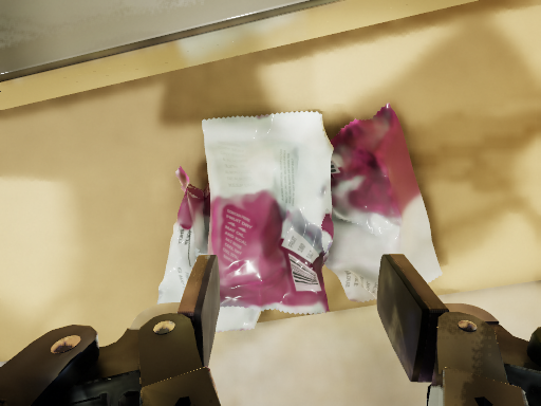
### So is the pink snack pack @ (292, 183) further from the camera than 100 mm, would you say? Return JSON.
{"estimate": true}

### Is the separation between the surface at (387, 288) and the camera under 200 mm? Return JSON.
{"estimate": true}

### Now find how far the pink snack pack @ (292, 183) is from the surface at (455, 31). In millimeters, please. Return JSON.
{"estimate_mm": 117}

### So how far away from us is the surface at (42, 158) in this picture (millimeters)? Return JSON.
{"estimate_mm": 228}

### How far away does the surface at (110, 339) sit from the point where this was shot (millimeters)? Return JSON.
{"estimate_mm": 267}

